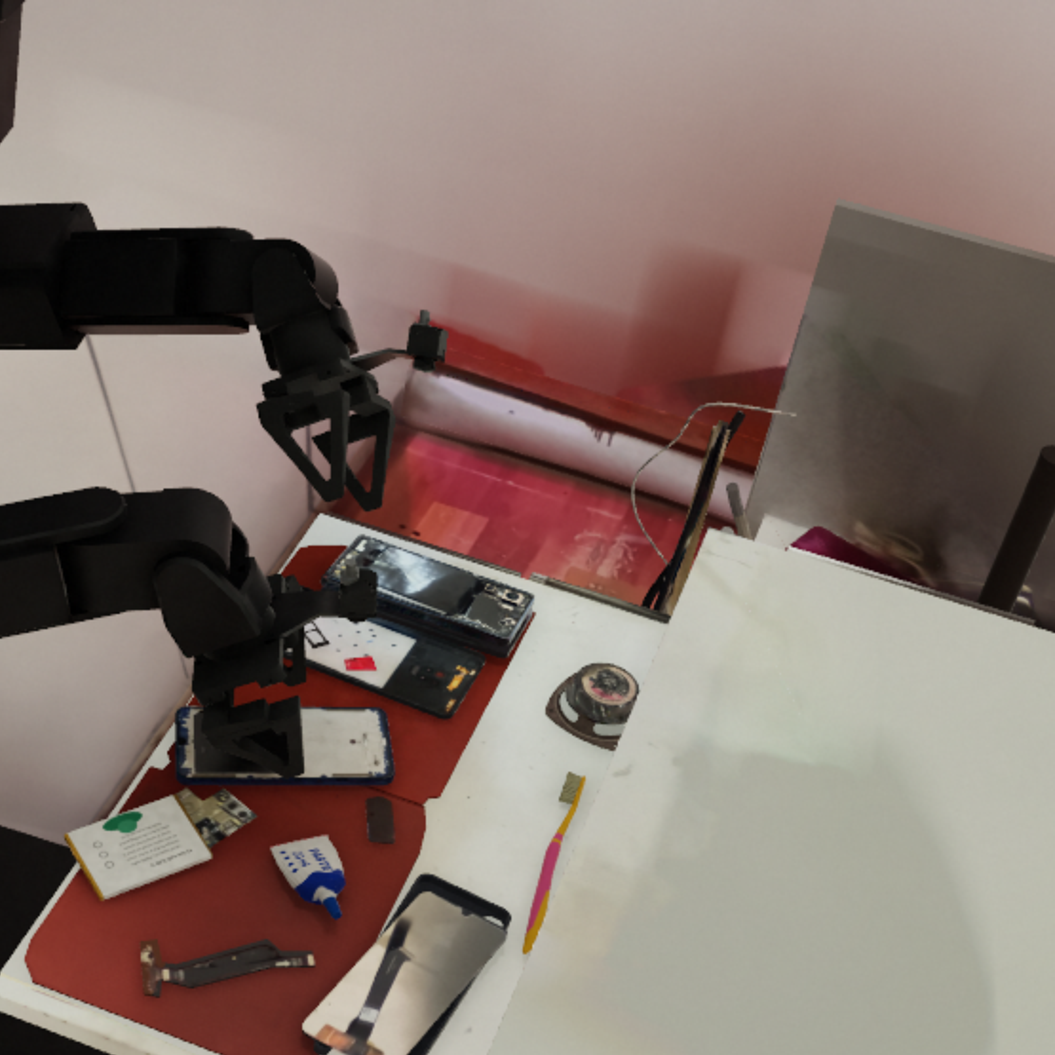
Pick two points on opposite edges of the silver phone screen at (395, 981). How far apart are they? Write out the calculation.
Physical size ≈ 6.6 cm
Opposite edges: (365, 954), (436, 1019)
Apparent size = sqrt((436 - 365)^2 + (1019 - 954)^2) = 96 px
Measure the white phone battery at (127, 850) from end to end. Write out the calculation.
Physical size ≈ 8.5 cm
Opposite edges: (81, 868), (194, 825)
Apparent size = sqrt((194 - 81)^2 + (868 - 825)^2) = 121 px
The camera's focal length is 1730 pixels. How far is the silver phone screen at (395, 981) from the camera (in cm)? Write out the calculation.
Depth = focal length * physical size / apparent size = 1730 * 6.6 / 96 = 118.9 cm
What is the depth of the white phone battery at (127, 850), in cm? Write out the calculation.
Depth = focal length * physical size / apparent size = 1730 * 8.5 / 121 = 121.5 cm
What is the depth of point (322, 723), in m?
1.323
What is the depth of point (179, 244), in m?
1.356
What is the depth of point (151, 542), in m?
1.116
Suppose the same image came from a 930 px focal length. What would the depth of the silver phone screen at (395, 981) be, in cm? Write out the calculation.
Depth = focal length * physical size / apparent size = 930 * 6.6 / 96 = 63.9 cm
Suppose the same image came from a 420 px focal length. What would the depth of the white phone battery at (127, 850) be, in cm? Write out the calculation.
Depth = focal length * physical size / apparent size = 420 * 8.5 / 121 = 29.5 cm
